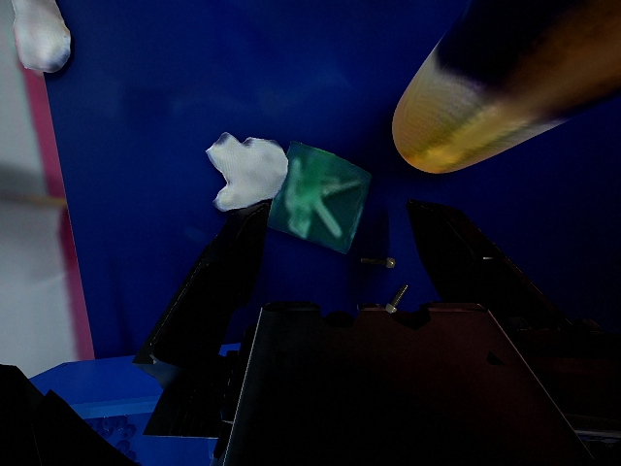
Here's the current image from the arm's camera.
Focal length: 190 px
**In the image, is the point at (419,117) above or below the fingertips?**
Above

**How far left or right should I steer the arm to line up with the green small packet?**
1.2 centimeters left

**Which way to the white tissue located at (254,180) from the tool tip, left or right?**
Left

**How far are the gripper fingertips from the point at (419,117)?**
5.6 centimeters

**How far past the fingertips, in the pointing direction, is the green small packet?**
0.9 centimeters

